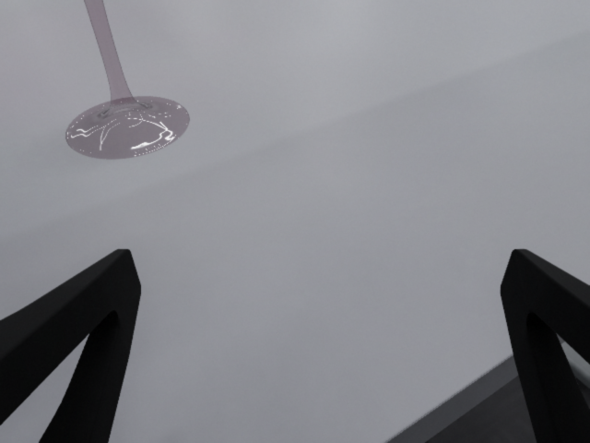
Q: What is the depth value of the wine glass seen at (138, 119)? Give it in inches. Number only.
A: 11
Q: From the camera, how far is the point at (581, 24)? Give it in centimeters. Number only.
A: 42
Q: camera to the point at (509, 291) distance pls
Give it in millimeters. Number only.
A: 115
